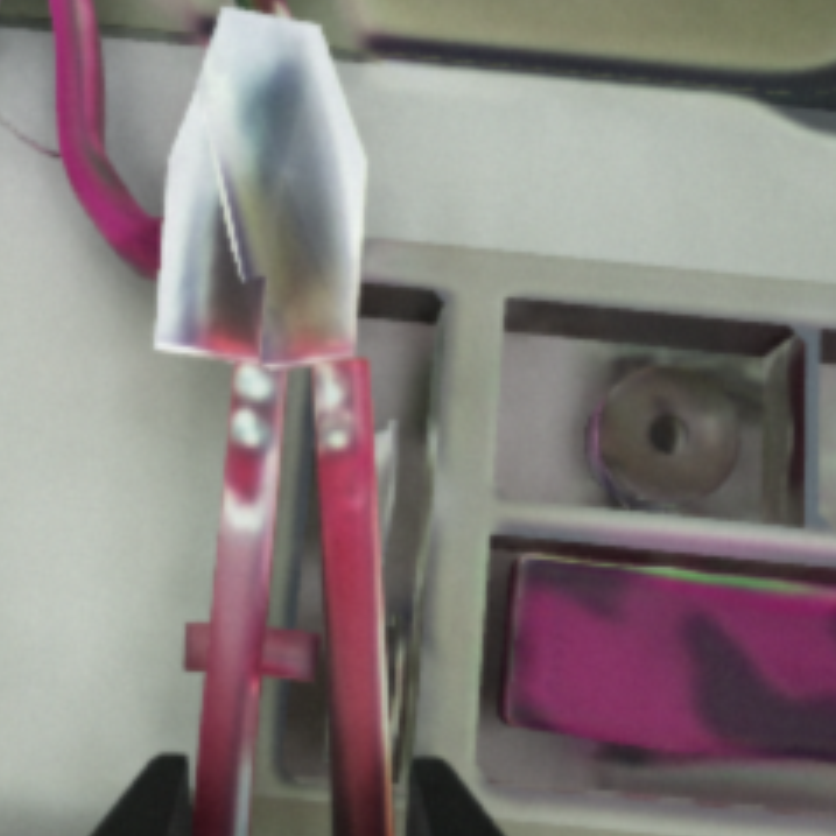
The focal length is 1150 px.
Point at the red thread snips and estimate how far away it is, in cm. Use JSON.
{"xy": [236, 211], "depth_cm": 12.1}
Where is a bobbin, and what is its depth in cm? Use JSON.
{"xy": [669, 480], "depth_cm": 16.4}
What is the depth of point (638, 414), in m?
0.17
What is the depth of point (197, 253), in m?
0.12
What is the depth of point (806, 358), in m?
0.16
